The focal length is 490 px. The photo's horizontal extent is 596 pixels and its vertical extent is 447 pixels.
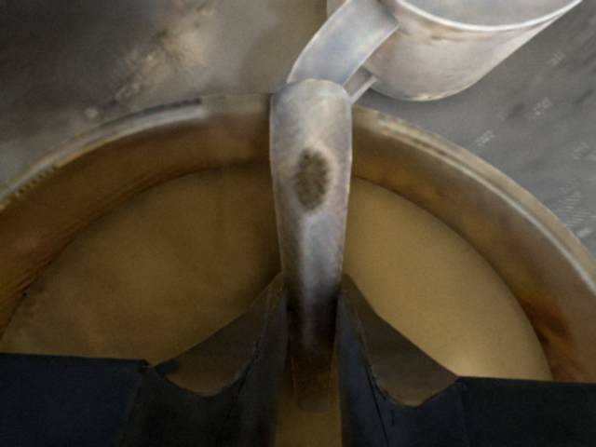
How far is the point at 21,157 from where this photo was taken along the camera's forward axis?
201mm

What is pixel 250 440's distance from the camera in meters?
0.088

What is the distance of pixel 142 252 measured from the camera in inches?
5.90

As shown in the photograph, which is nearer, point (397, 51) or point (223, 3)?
point (397, 51)

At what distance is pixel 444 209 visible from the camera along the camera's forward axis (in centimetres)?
14.3

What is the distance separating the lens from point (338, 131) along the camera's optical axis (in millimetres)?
116

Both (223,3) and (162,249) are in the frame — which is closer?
(162,249)

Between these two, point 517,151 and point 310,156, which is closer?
point 310,156

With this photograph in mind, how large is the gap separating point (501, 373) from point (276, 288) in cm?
7.6

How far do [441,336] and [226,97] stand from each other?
93 mm

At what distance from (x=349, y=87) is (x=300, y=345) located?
99 mm

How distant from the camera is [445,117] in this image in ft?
0.687

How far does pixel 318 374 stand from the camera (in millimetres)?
143

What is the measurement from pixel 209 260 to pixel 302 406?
5.2 cm

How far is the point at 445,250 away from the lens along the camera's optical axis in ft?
0.493

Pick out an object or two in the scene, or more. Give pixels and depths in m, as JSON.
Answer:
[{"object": "metal spoon", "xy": [304, 219], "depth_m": 0.124}]

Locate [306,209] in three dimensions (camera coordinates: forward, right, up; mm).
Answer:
(123, 2, 4)

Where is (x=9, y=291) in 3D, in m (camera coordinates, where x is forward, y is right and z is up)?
(0.143, -0.083, -0.020)
